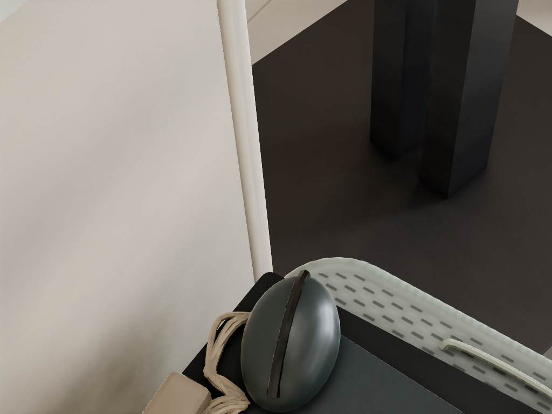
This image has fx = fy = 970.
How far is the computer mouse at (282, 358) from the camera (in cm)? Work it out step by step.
Actual size ≈ 9.1 cm
Edges: (259, 405), (320, 282)
Apparent size = √((320 − 259)² + (405 − 282)²) = 137 px
Distance = focal length × actual size ÷ apparent size = 970 × 9.1 ÷ 137 = 64.4 cm
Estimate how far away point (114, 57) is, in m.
0.516
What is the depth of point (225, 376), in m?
0.641
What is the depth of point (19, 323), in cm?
55.8
